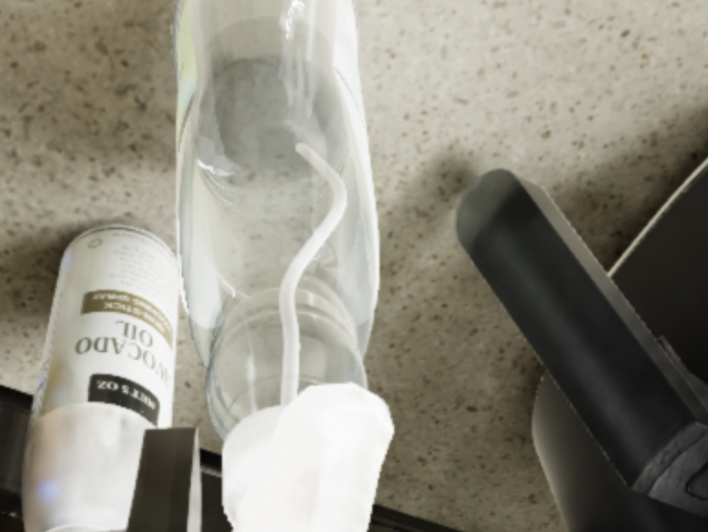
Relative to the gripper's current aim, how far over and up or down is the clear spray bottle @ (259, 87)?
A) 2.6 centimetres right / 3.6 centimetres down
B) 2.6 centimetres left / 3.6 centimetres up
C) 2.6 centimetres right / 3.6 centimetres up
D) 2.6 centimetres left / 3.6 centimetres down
B
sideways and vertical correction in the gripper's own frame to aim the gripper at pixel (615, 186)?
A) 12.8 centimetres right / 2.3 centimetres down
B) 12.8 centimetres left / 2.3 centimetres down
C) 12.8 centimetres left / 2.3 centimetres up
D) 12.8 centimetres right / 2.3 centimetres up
A
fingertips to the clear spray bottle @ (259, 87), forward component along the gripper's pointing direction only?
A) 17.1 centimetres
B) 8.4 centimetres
A
